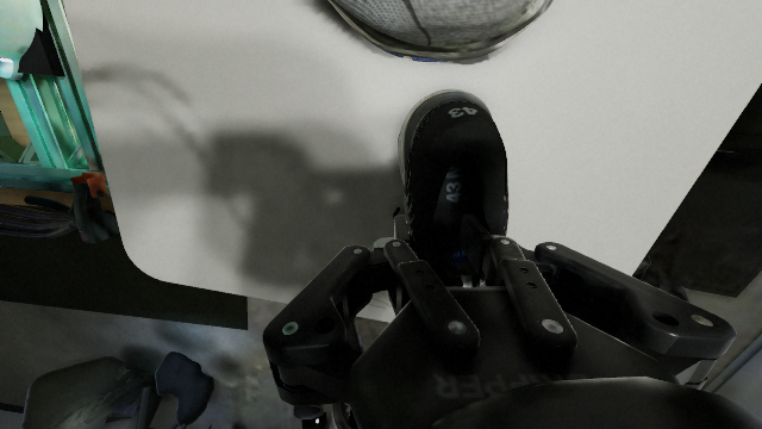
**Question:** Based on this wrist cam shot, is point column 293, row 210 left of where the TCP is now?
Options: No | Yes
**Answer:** Yes

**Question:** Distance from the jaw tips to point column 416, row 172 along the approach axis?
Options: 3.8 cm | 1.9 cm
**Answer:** 1.9 cm

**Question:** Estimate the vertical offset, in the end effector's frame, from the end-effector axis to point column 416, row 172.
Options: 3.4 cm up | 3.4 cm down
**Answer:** 3.4 cm up

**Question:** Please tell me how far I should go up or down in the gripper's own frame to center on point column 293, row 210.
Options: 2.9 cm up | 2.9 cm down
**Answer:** 2.9 cm down

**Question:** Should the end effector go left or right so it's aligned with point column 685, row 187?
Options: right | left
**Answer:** right

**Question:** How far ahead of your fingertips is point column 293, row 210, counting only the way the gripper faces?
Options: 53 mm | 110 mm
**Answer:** 110 mm

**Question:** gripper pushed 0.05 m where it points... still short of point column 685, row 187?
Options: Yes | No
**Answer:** Yes

